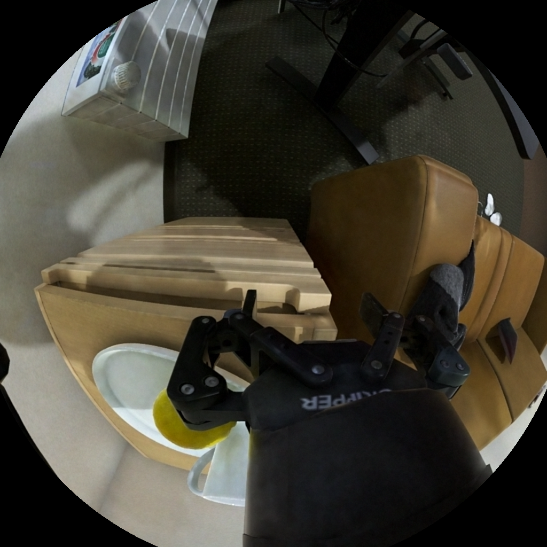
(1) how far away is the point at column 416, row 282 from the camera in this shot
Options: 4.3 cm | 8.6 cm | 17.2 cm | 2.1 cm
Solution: 17.2 cm
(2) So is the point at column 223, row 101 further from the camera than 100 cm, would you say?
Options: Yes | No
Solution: No
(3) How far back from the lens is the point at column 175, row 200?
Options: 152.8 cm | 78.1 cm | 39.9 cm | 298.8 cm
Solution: 78.1 cm
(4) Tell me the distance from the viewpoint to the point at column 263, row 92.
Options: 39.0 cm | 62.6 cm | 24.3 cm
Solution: 62.6 cm
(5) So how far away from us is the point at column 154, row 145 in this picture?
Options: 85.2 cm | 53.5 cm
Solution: 53.5 cm
